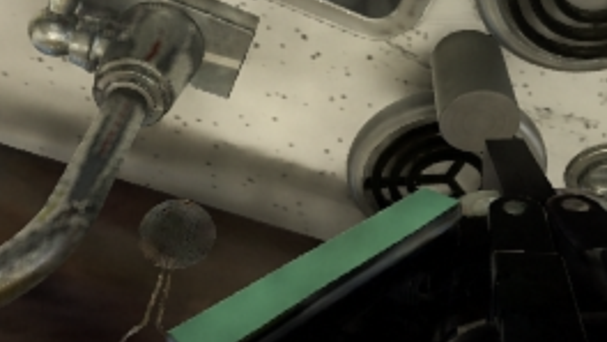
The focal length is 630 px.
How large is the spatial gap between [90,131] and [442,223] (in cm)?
20.6

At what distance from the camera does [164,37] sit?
1.050 feet

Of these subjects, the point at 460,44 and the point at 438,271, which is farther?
the point at 460,44

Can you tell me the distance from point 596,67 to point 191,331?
0.33m

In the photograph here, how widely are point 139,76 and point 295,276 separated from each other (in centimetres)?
22.4

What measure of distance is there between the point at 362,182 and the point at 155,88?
166 mm

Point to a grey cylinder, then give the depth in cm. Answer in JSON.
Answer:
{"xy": [463, 74], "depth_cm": 32.1}

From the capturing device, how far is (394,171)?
0.41 m

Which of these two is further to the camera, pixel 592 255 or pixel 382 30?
pixel 382 30

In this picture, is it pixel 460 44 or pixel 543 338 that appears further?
pixel 460 44

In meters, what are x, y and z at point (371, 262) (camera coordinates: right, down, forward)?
(0.011, 0.015, 0.103)

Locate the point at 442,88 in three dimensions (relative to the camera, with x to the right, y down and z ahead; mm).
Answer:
(74, -44, 328)

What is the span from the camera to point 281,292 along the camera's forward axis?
0.10m

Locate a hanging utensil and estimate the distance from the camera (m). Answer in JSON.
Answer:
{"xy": [191, 232], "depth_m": 0.368}

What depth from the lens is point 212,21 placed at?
34.4 cm

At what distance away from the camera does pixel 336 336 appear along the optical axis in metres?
0.10

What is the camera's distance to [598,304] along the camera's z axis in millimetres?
100

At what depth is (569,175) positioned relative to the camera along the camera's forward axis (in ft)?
1.36

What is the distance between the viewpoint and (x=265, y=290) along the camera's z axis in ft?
0.32
